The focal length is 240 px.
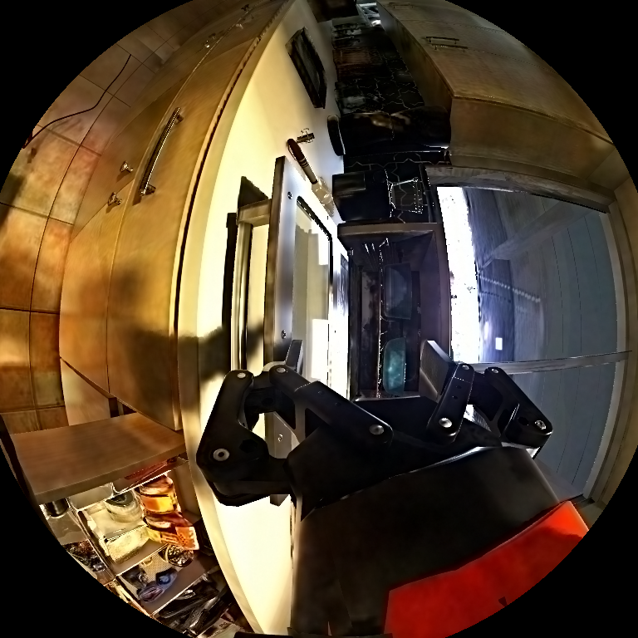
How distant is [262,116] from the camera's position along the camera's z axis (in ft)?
0.874

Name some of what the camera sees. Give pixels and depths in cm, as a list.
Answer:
- blue-grey container [396,293]: 38.1 cm
- glossy black cylinder [432,120]: 51.0 cm

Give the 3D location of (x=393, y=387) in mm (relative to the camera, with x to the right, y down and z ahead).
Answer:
(129, 119, 384)

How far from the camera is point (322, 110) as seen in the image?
572 mm

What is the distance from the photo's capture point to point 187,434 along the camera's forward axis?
0.197 m

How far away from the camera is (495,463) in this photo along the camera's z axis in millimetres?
31

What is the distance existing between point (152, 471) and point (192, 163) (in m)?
0.447

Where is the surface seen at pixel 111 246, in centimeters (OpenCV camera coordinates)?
(-36.9, -12.9, 29.2)

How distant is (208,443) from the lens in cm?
6.4

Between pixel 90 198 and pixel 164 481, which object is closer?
pixel 164 481

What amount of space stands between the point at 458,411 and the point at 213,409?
93 millimetres

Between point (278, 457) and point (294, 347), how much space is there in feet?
0.397

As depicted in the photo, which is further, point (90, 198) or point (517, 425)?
point (90, 198)

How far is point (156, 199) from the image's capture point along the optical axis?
246 millimetres

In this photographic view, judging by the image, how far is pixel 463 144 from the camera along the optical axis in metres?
0.614

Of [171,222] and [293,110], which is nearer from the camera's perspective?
[171,222]

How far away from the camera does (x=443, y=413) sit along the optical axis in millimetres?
74

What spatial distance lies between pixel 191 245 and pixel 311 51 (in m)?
0.869
